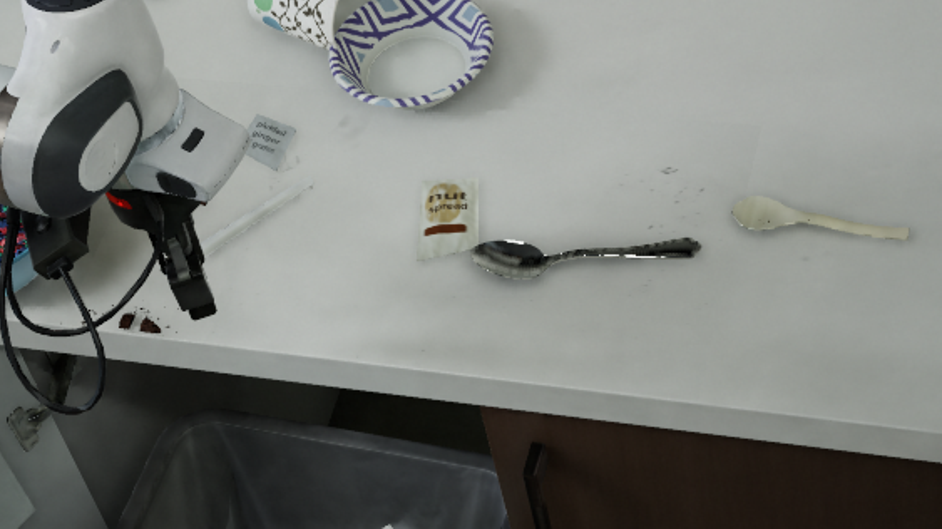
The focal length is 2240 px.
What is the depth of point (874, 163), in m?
1.912
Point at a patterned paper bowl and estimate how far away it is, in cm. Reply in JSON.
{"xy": [430, 47], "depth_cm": 209.7}
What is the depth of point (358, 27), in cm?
208.9
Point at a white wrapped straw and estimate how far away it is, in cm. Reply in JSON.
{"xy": [223, 235], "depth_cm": 198.0}
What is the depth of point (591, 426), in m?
1.861
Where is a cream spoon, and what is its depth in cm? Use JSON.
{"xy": [757, 213], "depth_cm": 189.4}
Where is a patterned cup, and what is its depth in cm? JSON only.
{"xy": [310, 14], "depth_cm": 206.9}
